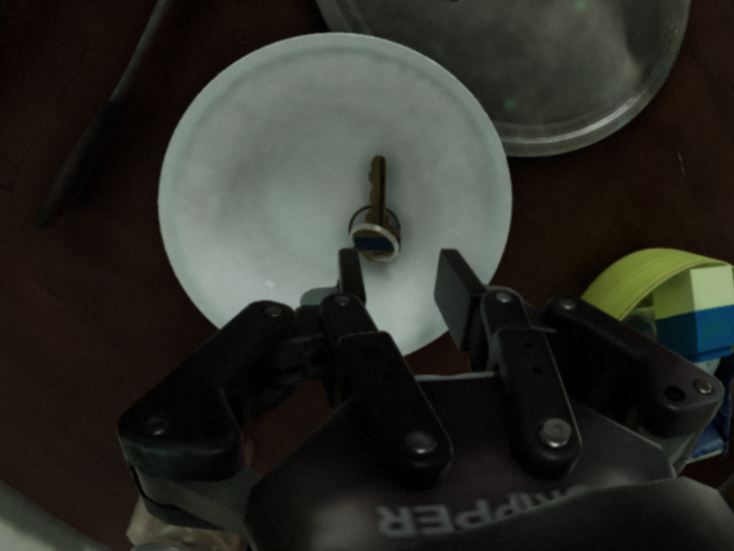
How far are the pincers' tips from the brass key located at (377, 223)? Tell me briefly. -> Right now, the brass key located at (377, 223) is 0.035 m from the gripper tips.
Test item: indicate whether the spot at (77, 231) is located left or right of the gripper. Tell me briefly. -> In this image, the spot at (77, 231) sits on the gripper's left.
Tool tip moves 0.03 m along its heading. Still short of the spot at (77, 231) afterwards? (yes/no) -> yes
